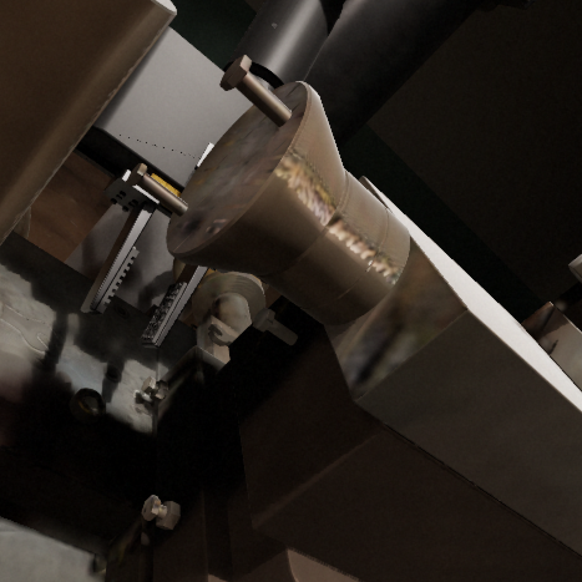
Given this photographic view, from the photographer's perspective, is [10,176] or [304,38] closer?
[10,176]

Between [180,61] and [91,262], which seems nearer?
[180,61]

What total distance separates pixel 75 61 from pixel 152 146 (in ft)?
0.34

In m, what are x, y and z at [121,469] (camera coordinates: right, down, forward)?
(-0.091, 0.095, 0.297)

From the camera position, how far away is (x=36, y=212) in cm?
182.4

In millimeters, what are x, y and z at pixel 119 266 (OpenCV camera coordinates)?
(-90, -13, 288)

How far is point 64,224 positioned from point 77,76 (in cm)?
185.7

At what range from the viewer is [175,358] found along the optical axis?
0.41m

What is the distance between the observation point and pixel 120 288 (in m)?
0.69

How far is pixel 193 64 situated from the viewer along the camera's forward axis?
30.7 cm

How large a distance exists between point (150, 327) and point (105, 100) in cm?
13.5

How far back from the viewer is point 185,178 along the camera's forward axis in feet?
0.99

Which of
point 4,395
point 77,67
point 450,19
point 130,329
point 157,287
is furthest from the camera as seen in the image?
point 157,287

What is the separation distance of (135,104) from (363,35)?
0.38 metres

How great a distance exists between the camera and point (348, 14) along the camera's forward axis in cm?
58.5

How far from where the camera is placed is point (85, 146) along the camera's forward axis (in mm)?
301

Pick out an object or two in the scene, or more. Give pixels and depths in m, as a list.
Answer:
- small round nut (89, 411): 0.296 m

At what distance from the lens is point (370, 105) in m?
0.64
